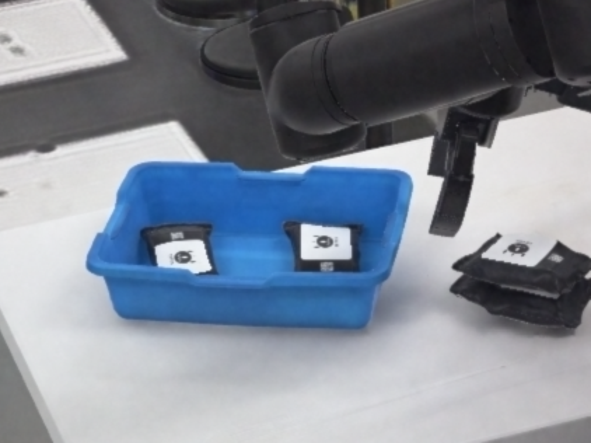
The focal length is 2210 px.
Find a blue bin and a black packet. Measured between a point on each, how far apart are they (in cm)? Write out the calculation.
Blue bin: at (266, 250), depth ≈ 244.3 cm
Black packet: at (513, 269), depth ≈ 225.1 cm
Gap in the image plane ≈ 24.8 cm
Depth gap = 244.3 - 225.1 = 19.2 cm
Distance = sqrt(gap in the image plane^2 + depth gap^2) = sqrt(24.8^2 + 19.2^2) = 31.4 cm
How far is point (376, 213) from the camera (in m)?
2.436
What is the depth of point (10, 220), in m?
4.117
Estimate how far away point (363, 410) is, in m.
2.161
